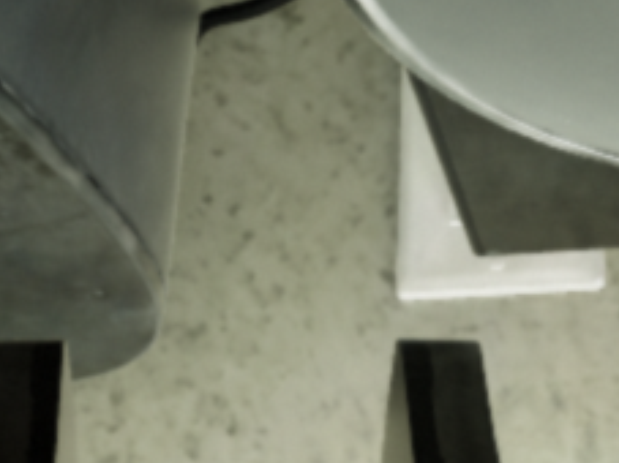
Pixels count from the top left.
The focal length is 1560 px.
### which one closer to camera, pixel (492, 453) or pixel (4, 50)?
pixel (492, 453)

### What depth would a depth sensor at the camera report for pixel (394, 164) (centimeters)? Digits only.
57.3

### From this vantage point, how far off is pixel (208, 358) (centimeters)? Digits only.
55.9

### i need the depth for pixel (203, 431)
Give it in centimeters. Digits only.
54.7

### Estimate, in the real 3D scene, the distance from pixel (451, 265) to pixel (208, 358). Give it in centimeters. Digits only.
9.3

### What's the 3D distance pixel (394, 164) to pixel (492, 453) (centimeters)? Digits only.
45.1

